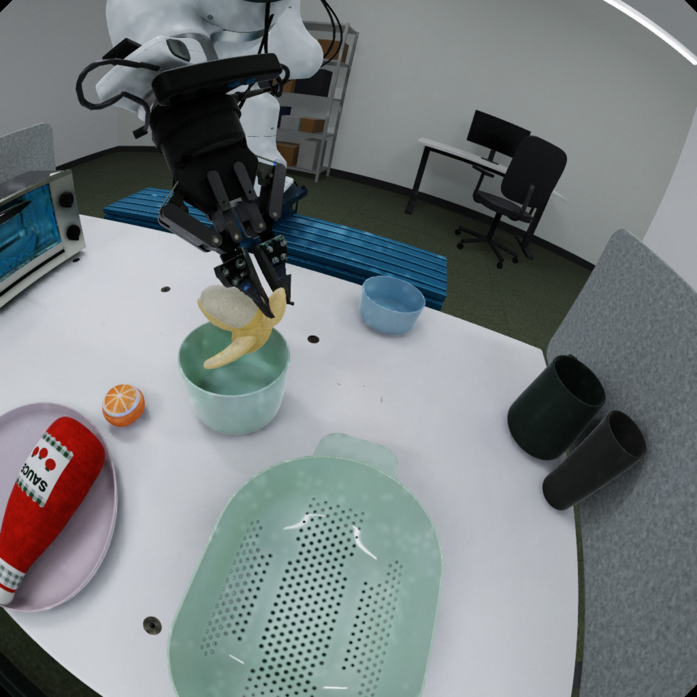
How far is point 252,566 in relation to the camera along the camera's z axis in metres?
0.268

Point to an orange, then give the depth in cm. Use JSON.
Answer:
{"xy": [128, 405], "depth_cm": 32.6}

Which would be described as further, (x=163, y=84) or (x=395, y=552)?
(x=395, y=552)

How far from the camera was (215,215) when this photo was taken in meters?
0.261

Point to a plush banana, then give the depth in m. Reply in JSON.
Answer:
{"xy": [246, 325], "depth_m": 0.314}

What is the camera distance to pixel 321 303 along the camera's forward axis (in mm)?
606

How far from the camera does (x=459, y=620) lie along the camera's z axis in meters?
0.252

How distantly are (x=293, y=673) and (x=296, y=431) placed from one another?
0.914 feet

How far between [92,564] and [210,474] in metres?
0.173

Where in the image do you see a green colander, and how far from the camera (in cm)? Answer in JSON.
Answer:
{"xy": [267, 499], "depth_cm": 28.1}

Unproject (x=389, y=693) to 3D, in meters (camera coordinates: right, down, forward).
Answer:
(0.033, 0.273, 0.161)

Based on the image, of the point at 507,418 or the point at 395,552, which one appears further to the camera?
the point at 507,418

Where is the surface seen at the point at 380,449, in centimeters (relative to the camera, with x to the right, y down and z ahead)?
(2.9, 9.1, 29.1)

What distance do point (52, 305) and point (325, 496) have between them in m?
0.607

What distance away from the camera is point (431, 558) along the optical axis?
233 mm

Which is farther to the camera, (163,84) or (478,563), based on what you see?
(478,563)

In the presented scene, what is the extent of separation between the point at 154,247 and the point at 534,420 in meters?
0.821

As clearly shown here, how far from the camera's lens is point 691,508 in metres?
0.179

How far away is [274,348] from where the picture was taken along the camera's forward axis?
1.352ft

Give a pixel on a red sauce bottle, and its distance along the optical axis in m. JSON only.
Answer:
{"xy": [58, 455], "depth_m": 0.221}

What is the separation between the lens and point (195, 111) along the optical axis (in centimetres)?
19.7
